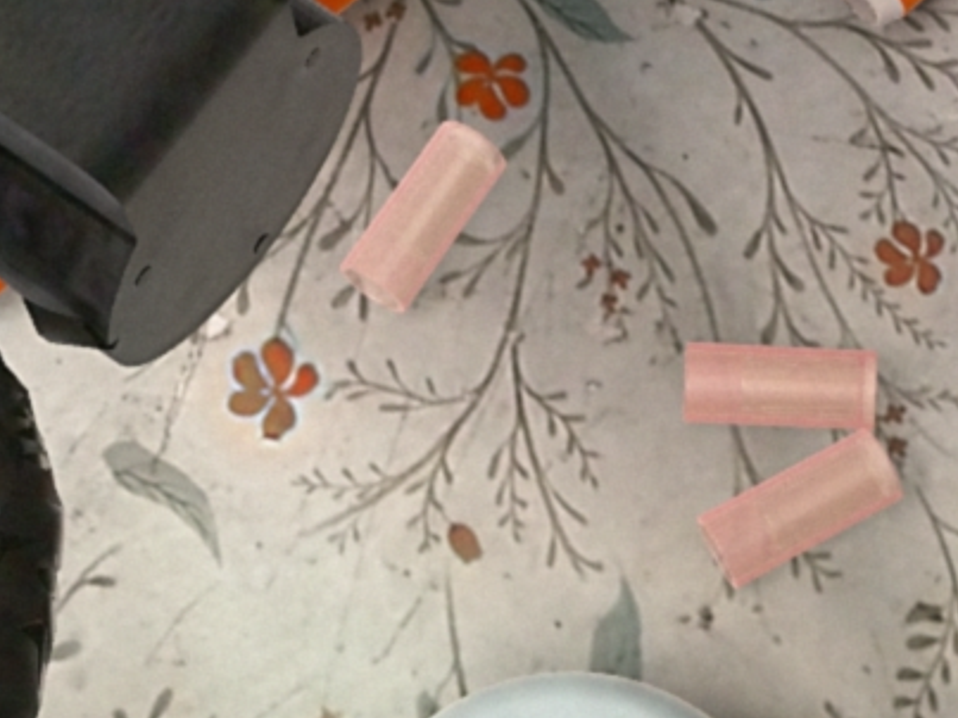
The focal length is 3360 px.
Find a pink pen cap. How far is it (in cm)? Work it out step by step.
Position in the image: (379, 253)
Opposite edges: (366, 296), (481, 135)
Size in pixels = √((481 − 366)² + (296 − 135)²) = 198 px
True size ≈ 3.8 cm
Distance = focal length × true size / size in pixels = 3360 × 3.8 / 198 = 64.5 cm
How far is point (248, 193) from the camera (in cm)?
46.9
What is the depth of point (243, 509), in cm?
63.2
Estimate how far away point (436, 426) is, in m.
0.635
